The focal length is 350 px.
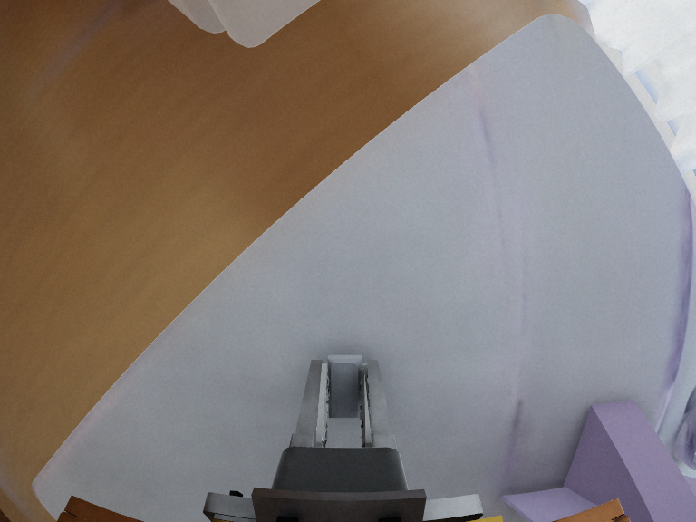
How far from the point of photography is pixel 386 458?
57mm

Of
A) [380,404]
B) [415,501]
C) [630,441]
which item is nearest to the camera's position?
[415,501]

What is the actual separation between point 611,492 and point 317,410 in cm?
18.1

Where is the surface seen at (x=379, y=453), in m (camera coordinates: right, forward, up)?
(0.006, 0.059, -0.037)

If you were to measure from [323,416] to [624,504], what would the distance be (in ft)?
0.58

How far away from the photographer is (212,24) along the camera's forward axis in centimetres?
75.0

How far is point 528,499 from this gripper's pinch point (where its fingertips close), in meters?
0.16

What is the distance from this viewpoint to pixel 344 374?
0.451ft

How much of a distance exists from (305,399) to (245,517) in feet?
0.17

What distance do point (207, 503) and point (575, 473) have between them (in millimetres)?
225

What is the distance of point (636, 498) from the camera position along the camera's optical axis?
4.13 inches

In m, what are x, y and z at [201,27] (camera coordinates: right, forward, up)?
(-0.416, 0.769, 0.664)

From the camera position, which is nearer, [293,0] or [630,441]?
[630,441]

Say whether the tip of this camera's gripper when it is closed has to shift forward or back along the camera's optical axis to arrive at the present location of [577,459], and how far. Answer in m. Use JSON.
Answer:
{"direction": "forward", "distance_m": 0.028}

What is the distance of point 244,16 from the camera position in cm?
66.0

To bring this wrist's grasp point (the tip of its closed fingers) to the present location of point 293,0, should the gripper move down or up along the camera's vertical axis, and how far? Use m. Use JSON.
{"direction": "up", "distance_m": 0.729}

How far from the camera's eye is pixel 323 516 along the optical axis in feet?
0.14

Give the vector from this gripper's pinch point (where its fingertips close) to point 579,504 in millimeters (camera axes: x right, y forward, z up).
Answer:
(143, 1, -101)

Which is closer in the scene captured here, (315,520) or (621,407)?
(315,520)

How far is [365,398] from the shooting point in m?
0.12

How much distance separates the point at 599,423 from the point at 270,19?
0.99m

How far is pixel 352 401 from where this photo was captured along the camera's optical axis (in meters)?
0.14

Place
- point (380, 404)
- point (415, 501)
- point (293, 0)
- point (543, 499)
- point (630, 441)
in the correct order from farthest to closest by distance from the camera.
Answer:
point (293, 0)
point (543, 499)
point (630, 441)
point (380, 404)
point (415, 501)

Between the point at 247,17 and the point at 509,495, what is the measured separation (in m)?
0.96

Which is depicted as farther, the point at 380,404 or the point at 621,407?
the point at 621,407

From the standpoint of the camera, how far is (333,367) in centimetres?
13.7

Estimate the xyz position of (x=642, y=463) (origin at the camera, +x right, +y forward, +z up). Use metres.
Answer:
(0.166, 0.121, -0.114)
